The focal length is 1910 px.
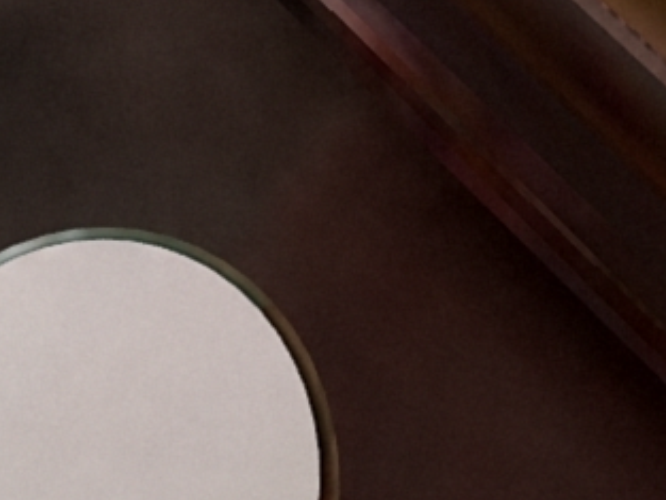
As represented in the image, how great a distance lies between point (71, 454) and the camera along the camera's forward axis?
93 mm

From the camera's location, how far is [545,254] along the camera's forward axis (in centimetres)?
17.6

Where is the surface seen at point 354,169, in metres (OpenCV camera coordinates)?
(0.002, -0.009, 0.203)

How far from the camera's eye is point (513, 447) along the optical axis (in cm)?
19.5

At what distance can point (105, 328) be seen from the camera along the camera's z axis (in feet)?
0.313

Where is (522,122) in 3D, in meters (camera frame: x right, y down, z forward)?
(0.010, -0.007, 0.102)

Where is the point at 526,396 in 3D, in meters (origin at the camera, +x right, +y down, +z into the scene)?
(0.020, 0.015, 0.197)

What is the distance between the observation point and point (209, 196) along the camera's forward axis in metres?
0.201

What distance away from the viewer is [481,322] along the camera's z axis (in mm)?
199

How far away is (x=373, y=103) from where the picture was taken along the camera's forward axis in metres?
0.205

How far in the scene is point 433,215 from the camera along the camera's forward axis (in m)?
0.202

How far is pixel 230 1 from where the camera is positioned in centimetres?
20.8
